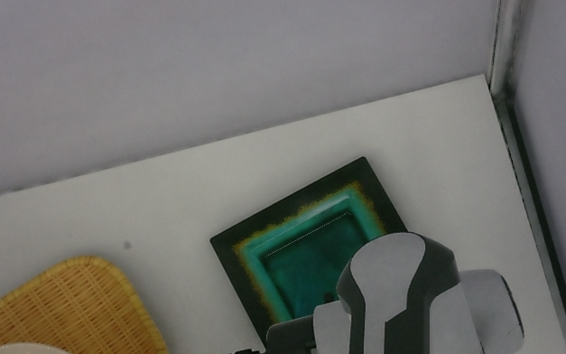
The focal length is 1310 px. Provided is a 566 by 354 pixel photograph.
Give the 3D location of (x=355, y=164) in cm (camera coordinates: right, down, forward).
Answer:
(8.4, -1.4, 152.9)

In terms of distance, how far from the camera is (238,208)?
155.8cm

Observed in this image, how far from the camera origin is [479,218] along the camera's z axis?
1.525m

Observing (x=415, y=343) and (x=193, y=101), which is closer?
(x=415, y=343)

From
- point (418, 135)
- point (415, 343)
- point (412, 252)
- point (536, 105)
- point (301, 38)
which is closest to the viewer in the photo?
point (415, 343)

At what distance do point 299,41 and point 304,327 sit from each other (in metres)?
0.327

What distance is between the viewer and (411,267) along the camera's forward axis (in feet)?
3.388

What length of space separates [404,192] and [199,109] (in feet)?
0.862

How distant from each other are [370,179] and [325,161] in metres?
0.067

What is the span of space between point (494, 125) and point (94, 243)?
0.497 metres

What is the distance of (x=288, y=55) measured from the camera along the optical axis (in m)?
1.392

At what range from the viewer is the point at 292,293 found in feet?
4.983

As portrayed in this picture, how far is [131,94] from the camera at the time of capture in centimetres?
139.9

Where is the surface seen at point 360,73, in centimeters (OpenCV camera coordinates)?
(8.9, -11.8, 149.5)

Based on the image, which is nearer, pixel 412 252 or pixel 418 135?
pixel 412 252

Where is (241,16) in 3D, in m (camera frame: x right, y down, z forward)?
(-0.040, -0.155, 1.268)

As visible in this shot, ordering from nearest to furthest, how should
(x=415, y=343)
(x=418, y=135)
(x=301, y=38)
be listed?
(x=415, y=343) → (x=301, y=38) → (x=418, y=135)

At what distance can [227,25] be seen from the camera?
4.204 ft

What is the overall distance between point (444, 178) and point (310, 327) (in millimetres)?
414

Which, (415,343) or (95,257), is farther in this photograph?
(95,257)

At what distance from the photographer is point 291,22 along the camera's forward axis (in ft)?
4.289

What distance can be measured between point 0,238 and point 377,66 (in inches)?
19.73

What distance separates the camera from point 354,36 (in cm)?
138.2
